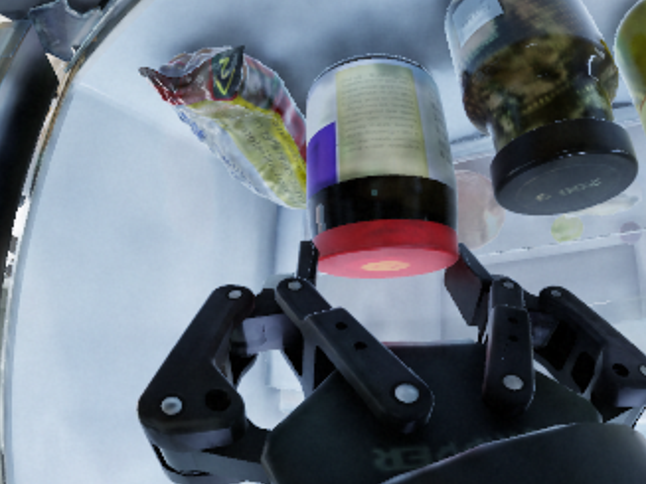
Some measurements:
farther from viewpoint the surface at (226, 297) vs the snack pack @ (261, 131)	the snack pack @ (261, 131)
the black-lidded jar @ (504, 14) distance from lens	10.7 centimeters
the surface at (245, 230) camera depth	29.2 centimeters
